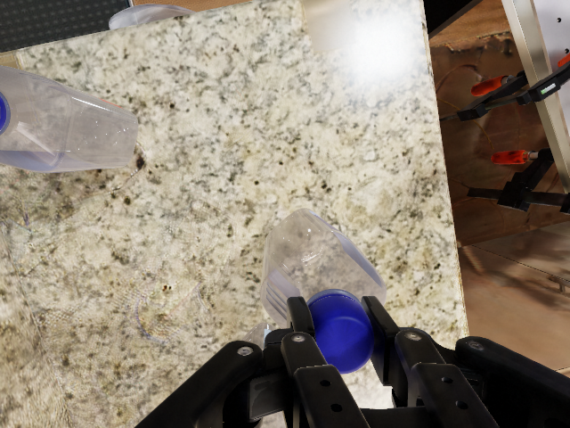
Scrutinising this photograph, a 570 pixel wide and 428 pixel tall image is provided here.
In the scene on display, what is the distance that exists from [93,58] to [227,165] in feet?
0.546

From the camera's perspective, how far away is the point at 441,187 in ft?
1.238

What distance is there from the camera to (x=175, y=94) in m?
0.344

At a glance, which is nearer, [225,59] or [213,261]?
[225,59]

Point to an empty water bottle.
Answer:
[85, 126]

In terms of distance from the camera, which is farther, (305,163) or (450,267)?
(450,267)

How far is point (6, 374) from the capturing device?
1.042 feet

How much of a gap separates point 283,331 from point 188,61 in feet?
0.994

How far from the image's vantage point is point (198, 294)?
1.234ft

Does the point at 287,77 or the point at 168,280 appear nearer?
the point at 287,77

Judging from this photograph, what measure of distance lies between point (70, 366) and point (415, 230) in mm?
417

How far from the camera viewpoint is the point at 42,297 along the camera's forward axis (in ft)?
1.197

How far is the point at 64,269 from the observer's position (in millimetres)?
362

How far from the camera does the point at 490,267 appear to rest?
38.14 inches

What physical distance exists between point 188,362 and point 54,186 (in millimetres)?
239

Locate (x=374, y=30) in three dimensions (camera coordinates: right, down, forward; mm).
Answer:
(92, -189, 348)

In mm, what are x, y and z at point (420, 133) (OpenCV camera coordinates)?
(148, -88, 367)

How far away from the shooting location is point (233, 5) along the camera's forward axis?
1.107 feet
